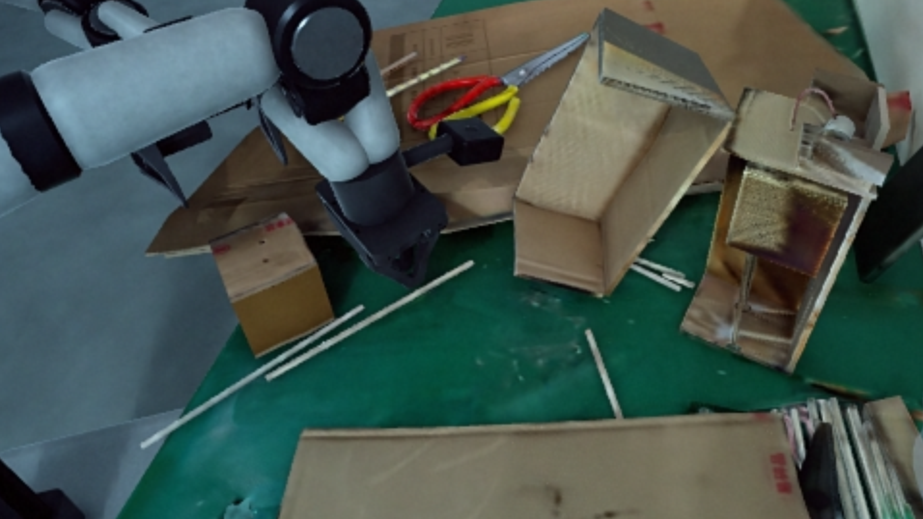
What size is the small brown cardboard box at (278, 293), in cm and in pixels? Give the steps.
True size ~ 10.6 cm
Edges: (248, 225), (298, 339)
Apparent size = sqrt((298 - 248)**2 + (339 - 225)**2) = 124 px
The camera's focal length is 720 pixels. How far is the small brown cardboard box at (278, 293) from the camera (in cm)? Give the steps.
Distance = focal length * true size / apparent size = 720 * 10.6 / 124 = 61.5 cm
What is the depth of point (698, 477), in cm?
46.9
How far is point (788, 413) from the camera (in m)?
0.52
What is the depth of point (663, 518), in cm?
45.1
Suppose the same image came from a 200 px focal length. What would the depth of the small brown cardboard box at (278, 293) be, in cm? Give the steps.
Distance = focal length * true size / apparent size = 200 * 10.6 / 124 = 17.1 cm
